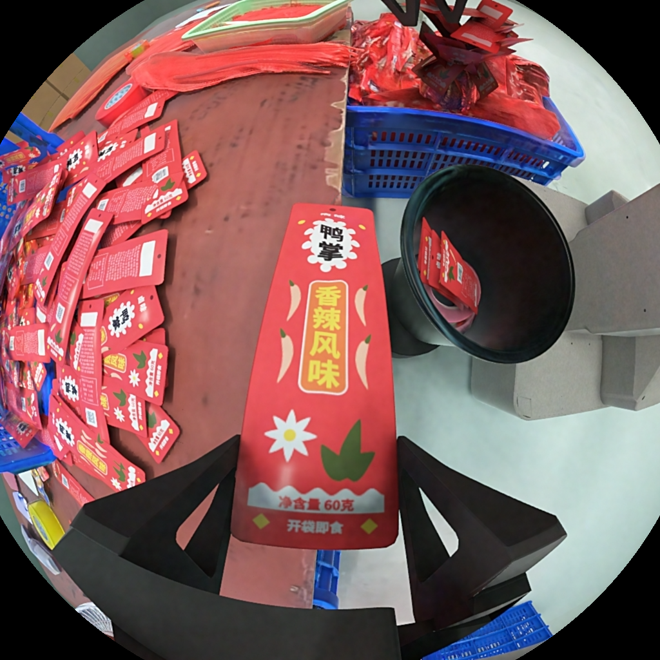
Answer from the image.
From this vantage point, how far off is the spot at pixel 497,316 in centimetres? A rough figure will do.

41

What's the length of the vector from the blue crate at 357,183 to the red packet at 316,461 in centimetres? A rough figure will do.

70

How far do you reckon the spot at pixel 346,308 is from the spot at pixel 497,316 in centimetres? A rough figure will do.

40

